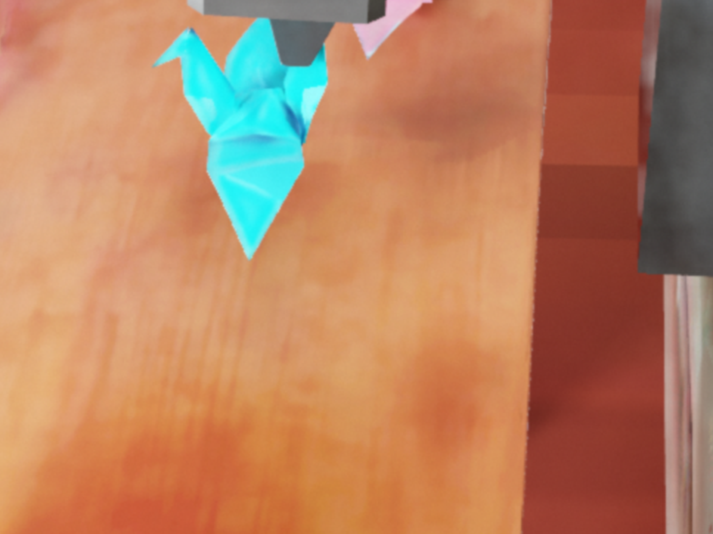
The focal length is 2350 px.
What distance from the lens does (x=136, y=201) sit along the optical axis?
2.933 ft

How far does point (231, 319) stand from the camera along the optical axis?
84.8 cm

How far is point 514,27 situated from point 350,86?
7.6cm

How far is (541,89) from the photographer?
93.6 cm

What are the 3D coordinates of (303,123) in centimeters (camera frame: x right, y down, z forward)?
(-1.9, -5.2, 85.4)

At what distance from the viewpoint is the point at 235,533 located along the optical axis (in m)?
0.778

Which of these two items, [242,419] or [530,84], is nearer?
[242,419]

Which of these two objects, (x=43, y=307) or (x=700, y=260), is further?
(x=700, y=260)

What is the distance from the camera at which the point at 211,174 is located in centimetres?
83.4

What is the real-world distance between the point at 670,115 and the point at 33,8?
0.305 metres

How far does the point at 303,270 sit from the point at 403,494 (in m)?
0.113

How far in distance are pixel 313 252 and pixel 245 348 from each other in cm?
5.4

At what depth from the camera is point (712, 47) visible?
41.81 inches

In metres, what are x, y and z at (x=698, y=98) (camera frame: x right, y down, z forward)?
(0.158, -0.078, 1.083)

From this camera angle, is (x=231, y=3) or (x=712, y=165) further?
(x=712, y=165)

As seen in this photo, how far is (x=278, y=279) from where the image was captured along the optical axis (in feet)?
2.830

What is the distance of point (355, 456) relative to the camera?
31.53 inches
